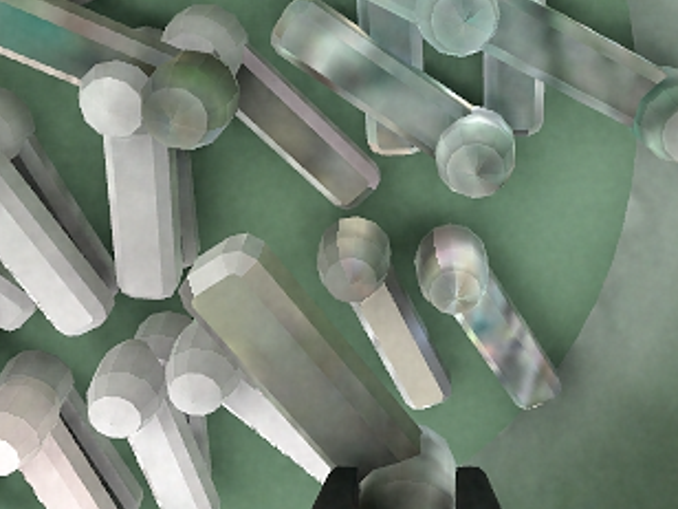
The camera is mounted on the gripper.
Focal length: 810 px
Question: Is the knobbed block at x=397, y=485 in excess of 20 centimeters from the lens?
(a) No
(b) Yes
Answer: (a)

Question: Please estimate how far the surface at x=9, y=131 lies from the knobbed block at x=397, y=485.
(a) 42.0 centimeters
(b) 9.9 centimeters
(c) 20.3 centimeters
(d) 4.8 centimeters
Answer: (b)

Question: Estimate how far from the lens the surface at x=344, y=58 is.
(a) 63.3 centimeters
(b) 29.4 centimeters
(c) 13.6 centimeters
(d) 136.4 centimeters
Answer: (c)

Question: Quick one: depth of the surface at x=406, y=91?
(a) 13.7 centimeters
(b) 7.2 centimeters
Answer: (a)

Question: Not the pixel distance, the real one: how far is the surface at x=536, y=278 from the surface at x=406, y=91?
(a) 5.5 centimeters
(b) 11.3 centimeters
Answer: (a)

